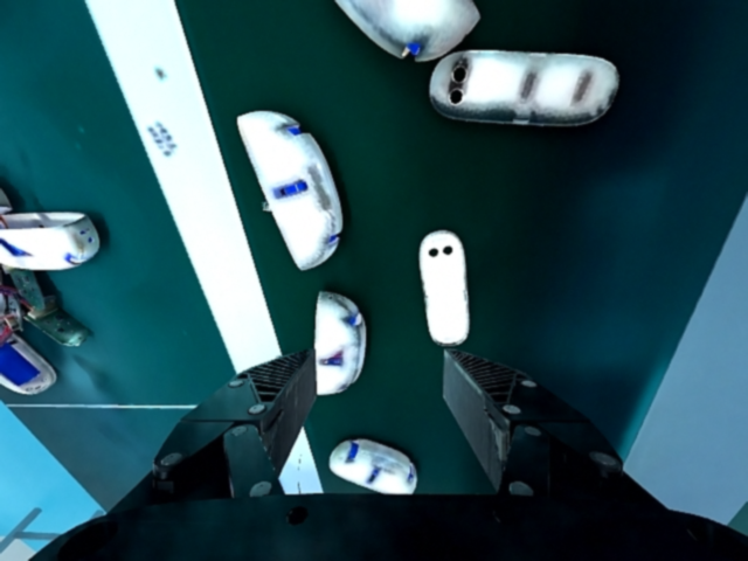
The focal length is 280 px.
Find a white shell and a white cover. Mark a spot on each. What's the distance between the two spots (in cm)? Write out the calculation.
White shell: pixel (345, 323), depth ≈ 20.6 cm
White cover: pixel (539, 74), depth ≈ 14.8 cm
Gap in the image plane ≈ 17.8 cm
Depth gap = 20.6 - 14.8 = 5.8 cm
Straight-line distance = √(gap in the image plane² + depth gap²) = √(17.8² + 5.8²) = 18.7 cm
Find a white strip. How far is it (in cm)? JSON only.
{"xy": [196, 191], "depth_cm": 19.9}
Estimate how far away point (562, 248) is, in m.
0.20
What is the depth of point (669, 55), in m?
0.15
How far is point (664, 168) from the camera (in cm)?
16.9
